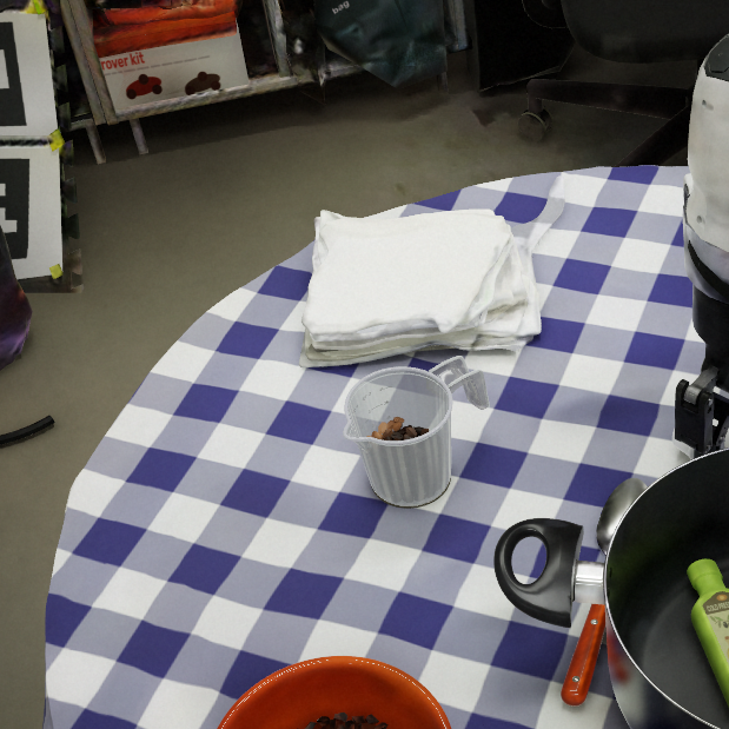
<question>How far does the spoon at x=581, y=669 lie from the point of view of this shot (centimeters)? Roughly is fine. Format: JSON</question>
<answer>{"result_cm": 101}</answer>
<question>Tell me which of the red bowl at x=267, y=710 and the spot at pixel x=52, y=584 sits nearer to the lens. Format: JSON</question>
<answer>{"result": "red bowl at x=267, y=710"}</answer>
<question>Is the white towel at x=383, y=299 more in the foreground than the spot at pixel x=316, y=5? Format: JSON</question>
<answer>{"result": true}</answer>
